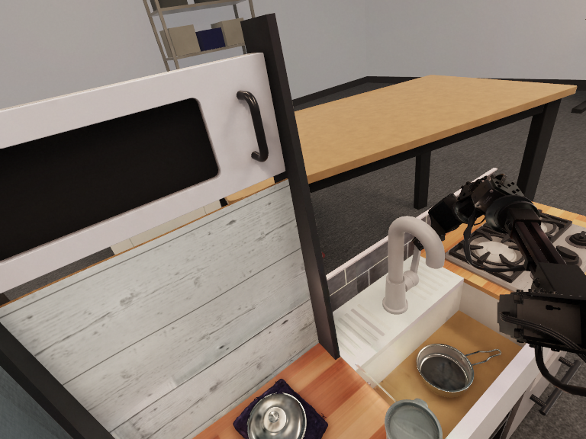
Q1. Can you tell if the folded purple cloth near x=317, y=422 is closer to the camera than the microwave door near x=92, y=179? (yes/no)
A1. no

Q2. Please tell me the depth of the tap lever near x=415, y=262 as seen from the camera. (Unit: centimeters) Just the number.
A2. 60.8

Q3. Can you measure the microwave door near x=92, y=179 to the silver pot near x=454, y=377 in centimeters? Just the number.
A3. 66.3

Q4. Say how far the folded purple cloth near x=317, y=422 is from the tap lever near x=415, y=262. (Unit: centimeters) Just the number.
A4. 33.1

